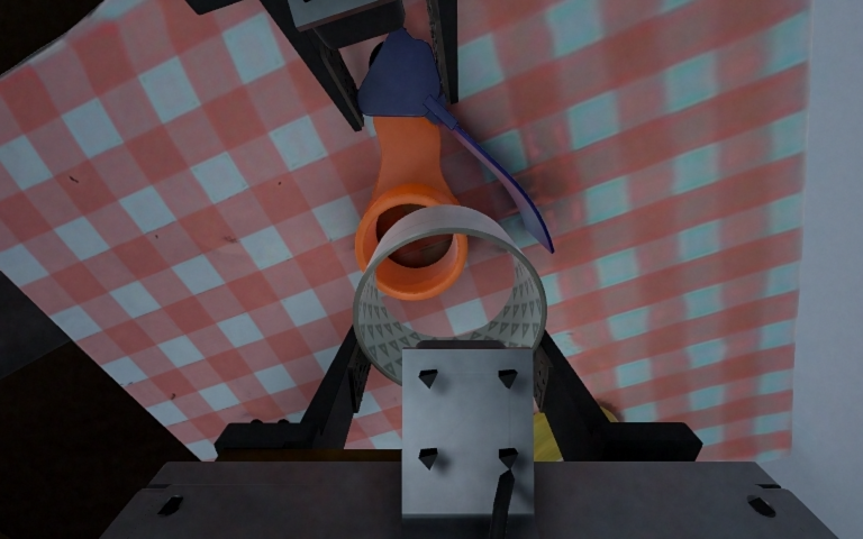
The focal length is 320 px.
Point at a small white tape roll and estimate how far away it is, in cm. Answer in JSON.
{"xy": [368, 325], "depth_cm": 14.5}
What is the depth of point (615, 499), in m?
0.070
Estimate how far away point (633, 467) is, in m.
0.076
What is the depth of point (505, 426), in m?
0.065
